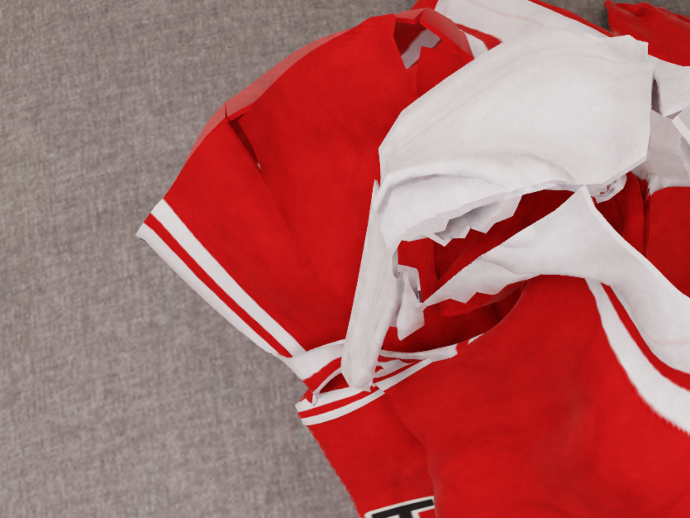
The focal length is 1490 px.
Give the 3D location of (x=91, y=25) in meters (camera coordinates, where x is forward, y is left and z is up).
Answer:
(0.755, 0.128, 0.118)

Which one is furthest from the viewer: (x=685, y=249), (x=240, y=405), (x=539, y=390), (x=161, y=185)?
(x=161, y=185)

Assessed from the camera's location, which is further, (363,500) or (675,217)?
(675,217)

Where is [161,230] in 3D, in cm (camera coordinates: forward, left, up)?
(44.0, 5.4, 0.8)

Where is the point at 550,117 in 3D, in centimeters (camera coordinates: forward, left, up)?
(32.3, -4.4, 3.1)

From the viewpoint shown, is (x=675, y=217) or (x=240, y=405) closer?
(x=675, y=217)

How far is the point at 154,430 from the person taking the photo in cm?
65.6

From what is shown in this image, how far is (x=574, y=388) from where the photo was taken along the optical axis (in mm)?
325

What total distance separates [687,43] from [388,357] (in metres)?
0.357

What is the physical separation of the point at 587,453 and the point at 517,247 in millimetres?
48

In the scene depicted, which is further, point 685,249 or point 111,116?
point 111,116

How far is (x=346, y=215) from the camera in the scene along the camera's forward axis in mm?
399

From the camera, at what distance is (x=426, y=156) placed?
32.4 cm

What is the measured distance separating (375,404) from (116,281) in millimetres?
299

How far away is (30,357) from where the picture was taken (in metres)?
0.691

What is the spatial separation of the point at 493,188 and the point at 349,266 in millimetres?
97

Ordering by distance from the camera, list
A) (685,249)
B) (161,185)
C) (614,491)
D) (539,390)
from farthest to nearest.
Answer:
(161,185), (685,249), (539,390), (614,491)

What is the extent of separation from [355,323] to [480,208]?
0.063 metres

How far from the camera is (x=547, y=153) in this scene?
0.315 meters

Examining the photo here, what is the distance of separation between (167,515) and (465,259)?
1.063ft

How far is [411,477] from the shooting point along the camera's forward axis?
410 millimetres

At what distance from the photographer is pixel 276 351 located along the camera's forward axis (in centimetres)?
44.0

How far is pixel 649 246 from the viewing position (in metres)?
0.605
